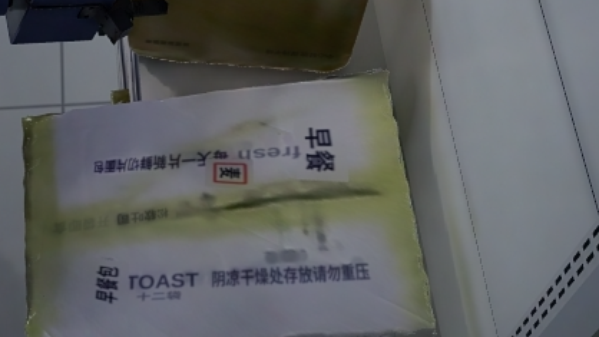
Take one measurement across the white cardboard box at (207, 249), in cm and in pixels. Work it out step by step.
Physical size ≈ 37.3 cm
Opposite edges: (25, 274), (415, 222)
Apparent size = √((415 - 25)² + (274 - 222)²) = 393 px
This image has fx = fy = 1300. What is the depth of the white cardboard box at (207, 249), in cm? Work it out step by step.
Depth = focal length · physical size / apparent size = 1300 · 37.3 / 393 = 123.4 cm
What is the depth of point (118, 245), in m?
1.219
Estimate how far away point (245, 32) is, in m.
1.442
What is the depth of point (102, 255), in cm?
121.2
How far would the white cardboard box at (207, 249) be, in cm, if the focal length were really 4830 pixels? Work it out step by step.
Depth = focal length · physical size / apparent size = 4830 · 37.3 / 393 = 458.4 cm
